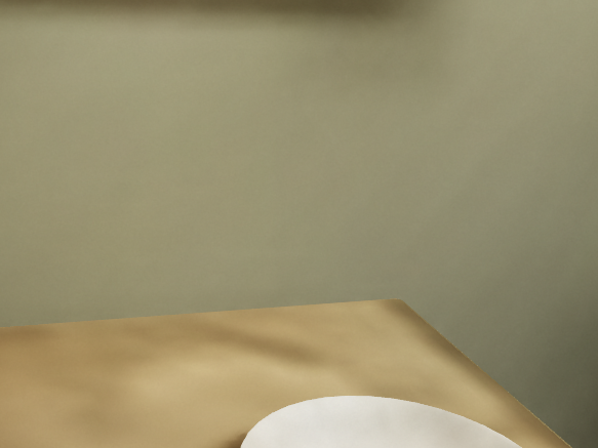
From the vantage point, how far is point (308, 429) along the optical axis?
403 millimetres

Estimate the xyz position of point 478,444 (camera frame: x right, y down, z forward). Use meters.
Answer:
(0.060, 0.074, 0.408)

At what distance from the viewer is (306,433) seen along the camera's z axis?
40.2 cm

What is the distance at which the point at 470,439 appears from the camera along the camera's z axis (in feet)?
1.34

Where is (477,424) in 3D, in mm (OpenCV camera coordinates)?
(60, 68, 412)

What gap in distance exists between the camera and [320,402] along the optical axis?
41.1 cm

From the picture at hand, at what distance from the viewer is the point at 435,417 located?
416mm

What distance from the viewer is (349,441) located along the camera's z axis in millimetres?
408

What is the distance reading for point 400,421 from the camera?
415 millimetres

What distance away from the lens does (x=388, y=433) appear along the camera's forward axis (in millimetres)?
413

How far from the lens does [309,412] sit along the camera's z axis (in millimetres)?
407

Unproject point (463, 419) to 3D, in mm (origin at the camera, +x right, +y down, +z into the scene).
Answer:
(55, 66, 414)
